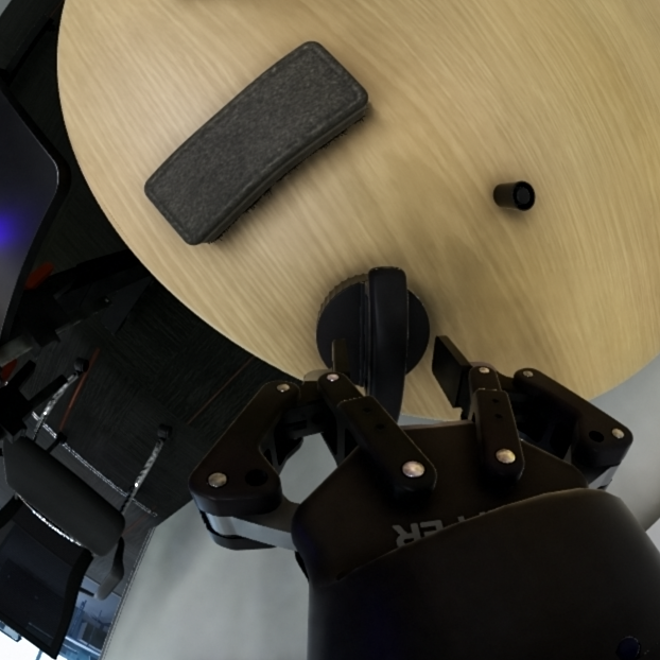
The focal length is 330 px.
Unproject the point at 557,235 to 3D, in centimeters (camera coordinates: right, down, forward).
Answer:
(16.3, -6.7, 18.9)

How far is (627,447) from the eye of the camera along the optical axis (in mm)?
69

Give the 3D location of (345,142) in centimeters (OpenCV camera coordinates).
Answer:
(0.9, -10.9, 17.0)

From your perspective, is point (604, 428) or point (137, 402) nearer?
point (604, 428)

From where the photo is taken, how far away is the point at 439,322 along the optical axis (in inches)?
8.34

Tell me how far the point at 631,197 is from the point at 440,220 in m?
0.188

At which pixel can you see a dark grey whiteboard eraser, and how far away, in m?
[259,158], 0.147 m

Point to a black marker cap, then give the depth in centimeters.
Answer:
(525, 197), 15.7 centimeters

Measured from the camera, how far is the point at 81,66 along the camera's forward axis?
0.439 feet

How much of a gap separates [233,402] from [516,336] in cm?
96.9

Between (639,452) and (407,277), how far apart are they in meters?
0.311

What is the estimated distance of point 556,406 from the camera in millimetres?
99

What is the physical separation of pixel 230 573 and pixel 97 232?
103.1 cm

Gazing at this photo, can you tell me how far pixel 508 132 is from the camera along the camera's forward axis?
0.541ft

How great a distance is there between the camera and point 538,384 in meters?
0.109

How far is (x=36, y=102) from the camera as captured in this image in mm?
621

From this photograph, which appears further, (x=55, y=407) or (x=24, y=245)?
(x=55, y=407)

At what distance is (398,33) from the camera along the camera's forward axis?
0.142 m

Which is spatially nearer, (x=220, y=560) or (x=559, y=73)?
(x=559, y=73)
